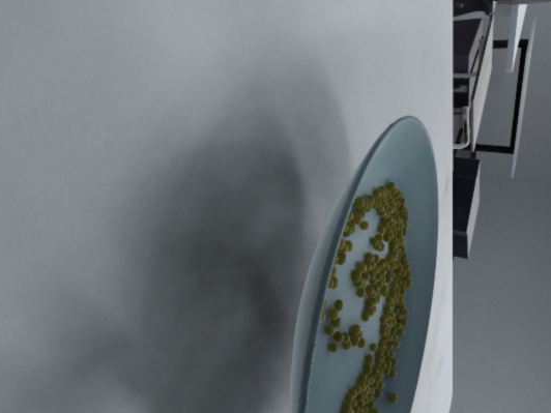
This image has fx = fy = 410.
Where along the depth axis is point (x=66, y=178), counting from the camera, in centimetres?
10.2
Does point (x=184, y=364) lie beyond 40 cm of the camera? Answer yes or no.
No.
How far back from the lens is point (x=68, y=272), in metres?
0.108
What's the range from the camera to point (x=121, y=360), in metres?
0.129
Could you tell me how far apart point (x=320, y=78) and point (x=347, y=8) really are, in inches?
2.0
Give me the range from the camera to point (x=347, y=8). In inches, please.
8.9
